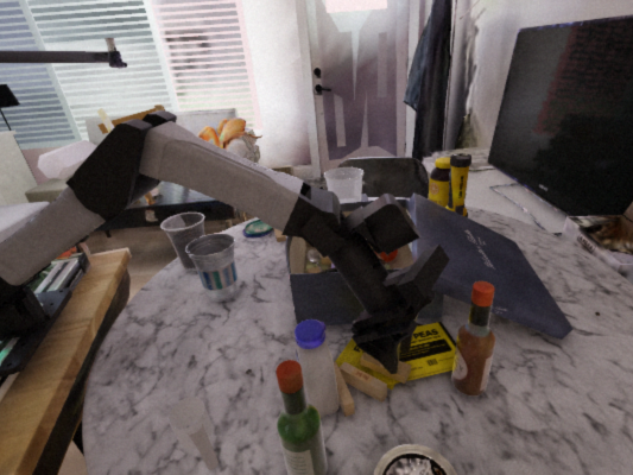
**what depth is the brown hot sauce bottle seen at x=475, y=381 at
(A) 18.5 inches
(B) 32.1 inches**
A

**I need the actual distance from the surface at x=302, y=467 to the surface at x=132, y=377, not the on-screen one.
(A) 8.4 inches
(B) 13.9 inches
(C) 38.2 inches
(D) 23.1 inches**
B

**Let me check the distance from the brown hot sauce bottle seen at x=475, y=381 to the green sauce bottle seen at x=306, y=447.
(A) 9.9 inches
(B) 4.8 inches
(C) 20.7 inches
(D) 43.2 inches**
A

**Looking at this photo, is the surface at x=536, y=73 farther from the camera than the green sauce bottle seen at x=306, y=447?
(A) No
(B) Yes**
B

